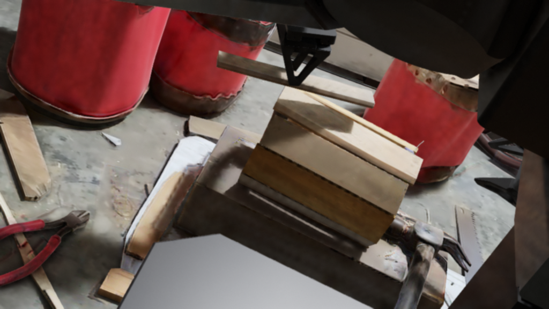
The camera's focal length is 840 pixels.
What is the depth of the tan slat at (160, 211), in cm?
129.0
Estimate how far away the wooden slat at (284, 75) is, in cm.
120.1
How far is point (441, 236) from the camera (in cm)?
134.0
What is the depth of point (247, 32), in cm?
146.1
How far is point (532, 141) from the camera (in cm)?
55.4
